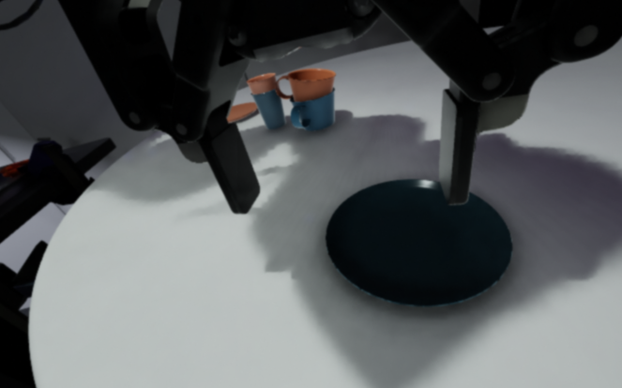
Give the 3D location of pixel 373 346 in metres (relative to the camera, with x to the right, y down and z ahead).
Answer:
(0.027, 0.066, 0.114)

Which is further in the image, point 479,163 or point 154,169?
point 154,169

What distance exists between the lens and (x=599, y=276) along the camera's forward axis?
114 mm

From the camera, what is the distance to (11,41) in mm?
1006

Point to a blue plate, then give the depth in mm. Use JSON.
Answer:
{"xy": [458, 246], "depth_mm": 141}

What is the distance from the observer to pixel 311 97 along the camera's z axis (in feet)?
0.99

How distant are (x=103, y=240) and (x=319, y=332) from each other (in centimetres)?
22.3

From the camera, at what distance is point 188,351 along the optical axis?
133 millimetres

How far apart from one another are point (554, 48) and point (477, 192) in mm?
131

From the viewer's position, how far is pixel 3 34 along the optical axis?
3.252 feet

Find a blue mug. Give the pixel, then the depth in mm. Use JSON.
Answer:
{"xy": [307, 111], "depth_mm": 313}

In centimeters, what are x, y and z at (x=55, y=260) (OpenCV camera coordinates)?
(-22.1, 5.7, 23.0)

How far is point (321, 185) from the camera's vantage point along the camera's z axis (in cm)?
22.7

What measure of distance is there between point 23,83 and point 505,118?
1681 millimetres

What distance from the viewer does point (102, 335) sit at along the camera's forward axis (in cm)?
15.3

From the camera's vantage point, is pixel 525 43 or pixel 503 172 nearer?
pixel 525 43

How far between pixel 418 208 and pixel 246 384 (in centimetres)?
13.6

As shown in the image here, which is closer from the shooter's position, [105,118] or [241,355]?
[241,355]

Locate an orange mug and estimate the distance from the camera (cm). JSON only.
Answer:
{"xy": [308, 79], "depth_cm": 33.8}

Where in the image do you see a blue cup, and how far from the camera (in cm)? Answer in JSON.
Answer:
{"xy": [269, 105], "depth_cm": 35.1}

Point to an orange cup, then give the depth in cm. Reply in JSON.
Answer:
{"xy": [260, 84], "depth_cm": 33.4}

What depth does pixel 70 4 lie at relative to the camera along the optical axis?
7.8 cm
